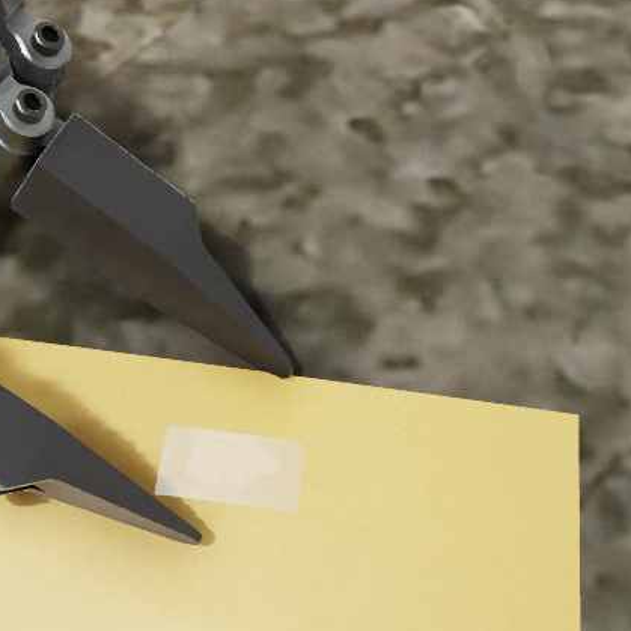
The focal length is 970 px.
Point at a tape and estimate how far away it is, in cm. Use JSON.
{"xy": [262, 464], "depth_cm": 17.7}
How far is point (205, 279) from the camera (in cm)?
17.2
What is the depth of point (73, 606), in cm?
16.7
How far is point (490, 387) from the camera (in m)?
0.190
